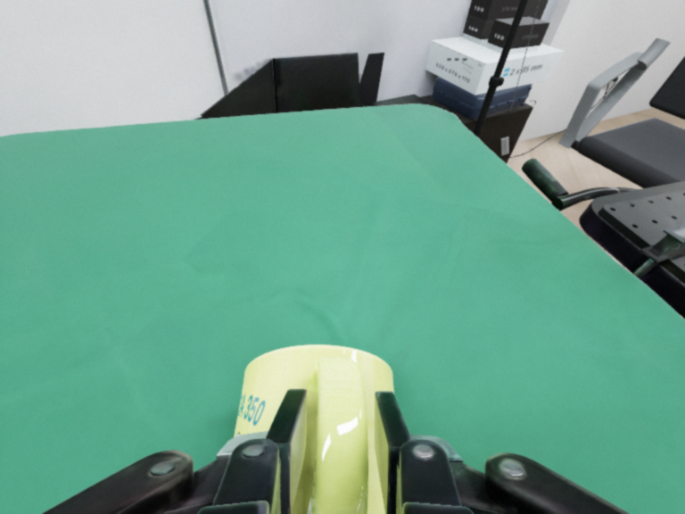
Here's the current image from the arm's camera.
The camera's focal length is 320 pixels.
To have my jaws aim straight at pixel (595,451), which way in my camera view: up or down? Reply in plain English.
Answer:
From the wrist cam's viewpoint, getting the tool on pixel (595,451) means going down.
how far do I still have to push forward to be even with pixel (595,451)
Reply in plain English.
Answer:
In the gripper's forward direction, the gap from the tips to pixel (595,451) measures 8.6 cm.
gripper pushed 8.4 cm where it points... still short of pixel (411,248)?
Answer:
Yes.
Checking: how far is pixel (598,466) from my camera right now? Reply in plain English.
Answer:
Pixel (598,466) is at a depth of 20.0 cm.
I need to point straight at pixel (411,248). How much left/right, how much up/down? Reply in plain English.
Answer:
Lining the jaws up with pixel (411,248) requires a translation of 7.1 cm right and 7.0 cm up.
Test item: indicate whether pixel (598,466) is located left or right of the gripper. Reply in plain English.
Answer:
The side of the gripper that pixel (598,466) is on is the right.
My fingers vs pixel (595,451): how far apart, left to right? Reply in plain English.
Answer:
The left-right offset of pixel (595,451) with respect to the end effector is 16.5 cm right.
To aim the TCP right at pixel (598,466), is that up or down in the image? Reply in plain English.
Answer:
To face pixel (598,466) head-on, the arm should shift in its camera frame down.
